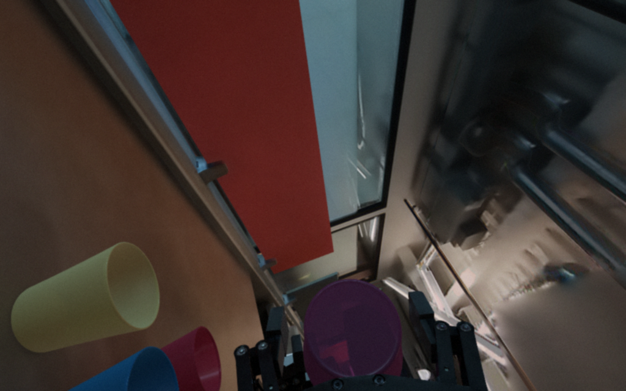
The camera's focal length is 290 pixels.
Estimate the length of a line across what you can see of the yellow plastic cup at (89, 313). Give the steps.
True size ≈ 6.2 cm
Edge pixels: (67, 269), (102, 338)
Apparent size = √((102 - 67)² + (338 - 269)²) = 77 px
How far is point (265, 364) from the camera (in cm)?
13.2
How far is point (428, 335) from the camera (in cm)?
13.8
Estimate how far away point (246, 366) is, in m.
0.132
